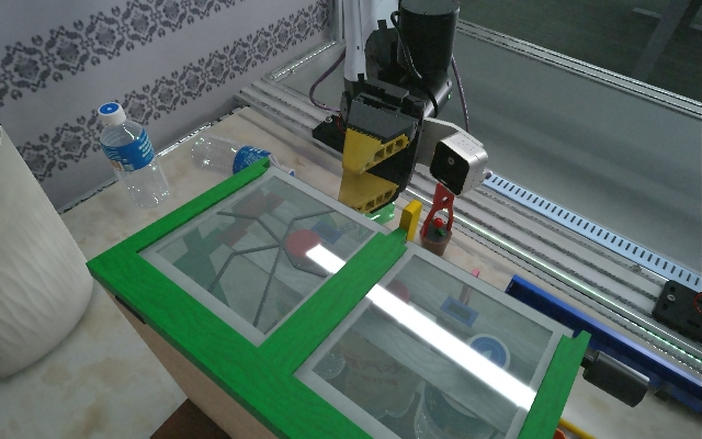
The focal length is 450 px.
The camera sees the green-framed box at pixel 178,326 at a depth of 0.265 m.
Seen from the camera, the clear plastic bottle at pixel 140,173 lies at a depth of 0.660 m.
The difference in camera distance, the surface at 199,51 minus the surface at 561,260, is 0.171 m.
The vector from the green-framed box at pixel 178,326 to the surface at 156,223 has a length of 0.095 m.
